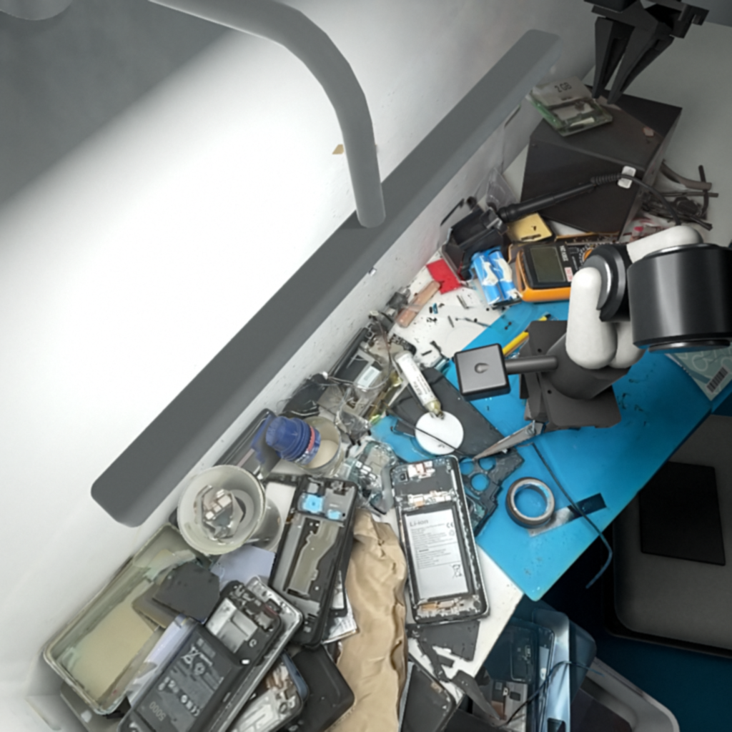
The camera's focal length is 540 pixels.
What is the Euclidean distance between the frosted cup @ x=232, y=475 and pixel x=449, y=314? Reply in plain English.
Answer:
The Euclidean distance from the frosted cup @ x=232, y=475 to pixel x=449, y=314 measures 36.8 centimetres.
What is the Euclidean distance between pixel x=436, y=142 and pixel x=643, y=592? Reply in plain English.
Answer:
The Euclidean distance from pixel x=436, y=142 to pixel x=643, y=592 measures 107.0 centimetres.
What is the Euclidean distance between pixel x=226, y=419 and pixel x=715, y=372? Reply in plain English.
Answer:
The Euclidean distance from pixel x=226, y=419 to pixel x=715, y=372 measures 66.3 centimetres.
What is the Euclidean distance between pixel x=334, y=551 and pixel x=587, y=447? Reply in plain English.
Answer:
The Euclidean distance from pixel x=334, y=551 to pixel x=587, y=447 measures 31.1 centimetres.
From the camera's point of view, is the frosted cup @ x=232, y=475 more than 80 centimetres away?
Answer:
no
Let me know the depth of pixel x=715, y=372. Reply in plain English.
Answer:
In camera coordinates, pixel x=715, y=372 has a depth of 66.2 centimetres.
